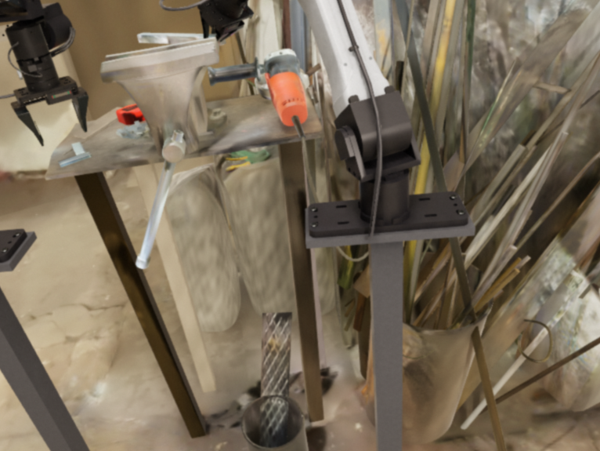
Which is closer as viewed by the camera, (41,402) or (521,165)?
(41,402)

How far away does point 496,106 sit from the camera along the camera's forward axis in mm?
1199

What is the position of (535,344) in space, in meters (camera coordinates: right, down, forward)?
(0.589, 0.299, 1.324)

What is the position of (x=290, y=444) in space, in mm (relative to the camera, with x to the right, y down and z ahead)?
(-25, 515, 1206)

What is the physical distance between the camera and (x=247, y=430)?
1.299 metres

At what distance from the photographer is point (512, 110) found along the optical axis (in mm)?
1192

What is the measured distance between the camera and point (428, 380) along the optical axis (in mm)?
1259

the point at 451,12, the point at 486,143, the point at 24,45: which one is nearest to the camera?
the point at 24,45

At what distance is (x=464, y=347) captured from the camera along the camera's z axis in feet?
3.950

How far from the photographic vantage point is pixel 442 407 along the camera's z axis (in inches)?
52.41

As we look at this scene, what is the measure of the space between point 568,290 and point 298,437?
767 millimetres

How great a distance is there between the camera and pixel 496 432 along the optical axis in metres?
1.222

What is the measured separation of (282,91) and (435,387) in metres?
0.805

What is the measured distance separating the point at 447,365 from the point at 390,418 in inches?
15.51

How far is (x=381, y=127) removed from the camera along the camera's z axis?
1.968ft

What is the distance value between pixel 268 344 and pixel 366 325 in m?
0.306

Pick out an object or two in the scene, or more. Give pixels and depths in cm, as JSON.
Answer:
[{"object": "dark bar", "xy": [484, 370], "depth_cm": 119.5}, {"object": "diamond-patterned metal strip", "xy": [276, 364], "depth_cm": 131.6}]

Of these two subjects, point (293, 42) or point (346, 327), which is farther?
point (346, 327)
